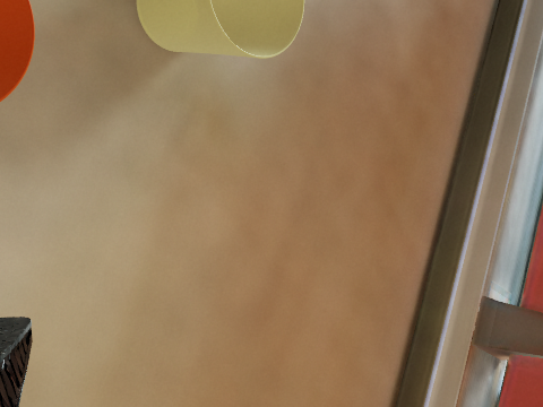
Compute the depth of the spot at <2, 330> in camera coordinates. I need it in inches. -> 6.9 inches
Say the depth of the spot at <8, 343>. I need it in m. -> 0.165 metres
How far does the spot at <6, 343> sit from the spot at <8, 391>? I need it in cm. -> 1.1 centimetres
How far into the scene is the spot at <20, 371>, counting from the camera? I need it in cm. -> 16.9 centimetres
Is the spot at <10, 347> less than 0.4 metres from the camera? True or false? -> true
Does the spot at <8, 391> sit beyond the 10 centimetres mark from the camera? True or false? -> true
